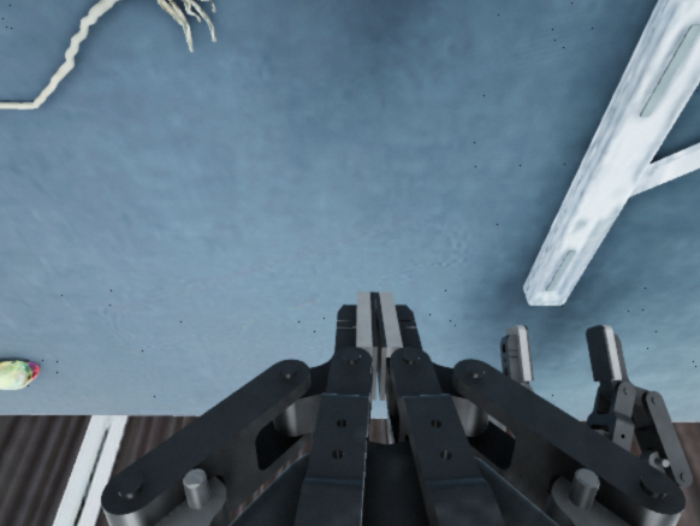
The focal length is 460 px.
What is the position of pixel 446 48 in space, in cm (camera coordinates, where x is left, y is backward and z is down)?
(-4.6, -22.3, -10.2)

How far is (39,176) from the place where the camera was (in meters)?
0.281

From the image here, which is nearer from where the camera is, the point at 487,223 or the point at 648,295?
the point at 487,223

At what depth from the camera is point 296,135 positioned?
25.9 centimetres

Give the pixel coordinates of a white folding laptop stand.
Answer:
(682,34)

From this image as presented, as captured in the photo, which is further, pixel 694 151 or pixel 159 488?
pixel 694 151

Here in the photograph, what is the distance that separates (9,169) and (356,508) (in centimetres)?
29.6

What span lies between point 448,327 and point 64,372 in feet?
1.266

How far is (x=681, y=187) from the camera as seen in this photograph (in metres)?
0.288

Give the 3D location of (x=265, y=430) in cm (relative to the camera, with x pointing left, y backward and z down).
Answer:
(2.5, -13.8, 5.0)

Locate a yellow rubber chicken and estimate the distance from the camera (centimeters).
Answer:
(12,380), 43.5 centimeters

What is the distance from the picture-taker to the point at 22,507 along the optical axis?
81.9 cm

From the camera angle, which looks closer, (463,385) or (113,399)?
(463,385)

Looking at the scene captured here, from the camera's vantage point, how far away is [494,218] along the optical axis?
1.011ft

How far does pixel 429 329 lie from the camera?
1.350 ft

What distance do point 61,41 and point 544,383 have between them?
0.496 meters

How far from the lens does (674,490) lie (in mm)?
98

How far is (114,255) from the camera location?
336mm

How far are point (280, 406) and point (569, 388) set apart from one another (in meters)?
0.469
